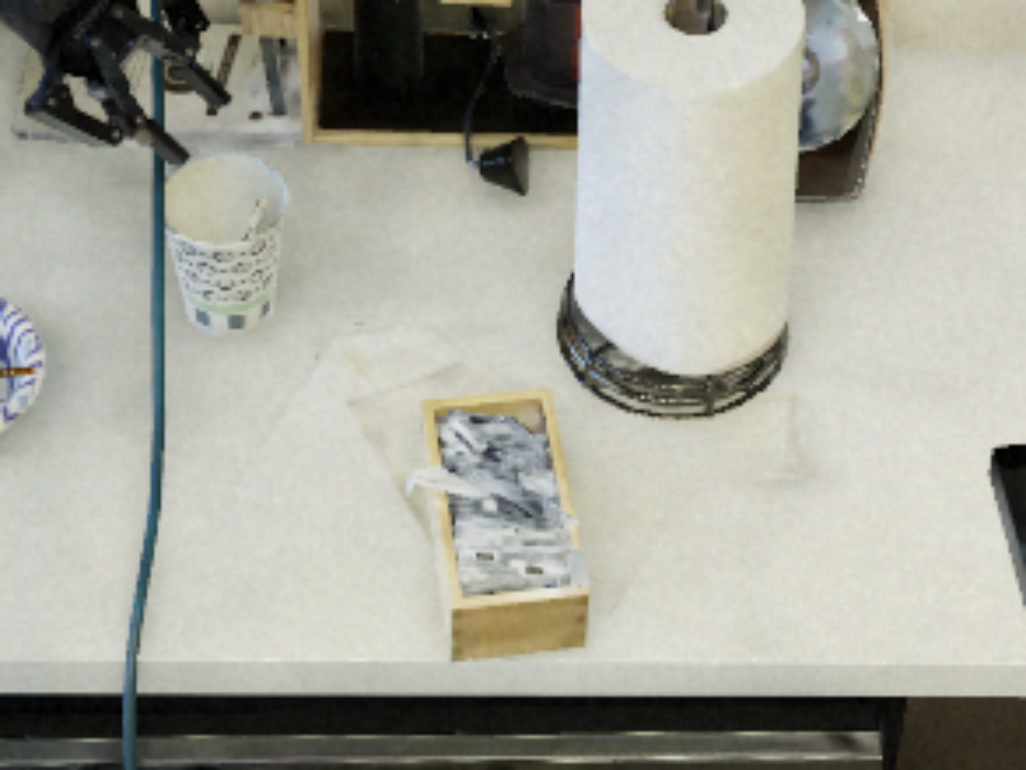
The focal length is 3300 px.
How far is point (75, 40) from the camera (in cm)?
208.2
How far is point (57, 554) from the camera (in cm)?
217.2
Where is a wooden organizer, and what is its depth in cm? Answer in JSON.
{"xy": [456, 64], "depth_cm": 250.7}
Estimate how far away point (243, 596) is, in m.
2.17
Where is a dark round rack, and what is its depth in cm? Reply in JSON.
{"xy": [576, 320], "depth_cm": 232.2}
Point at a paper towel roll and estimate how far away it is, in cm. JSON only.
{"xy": [677, 232], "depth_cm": 218.2}
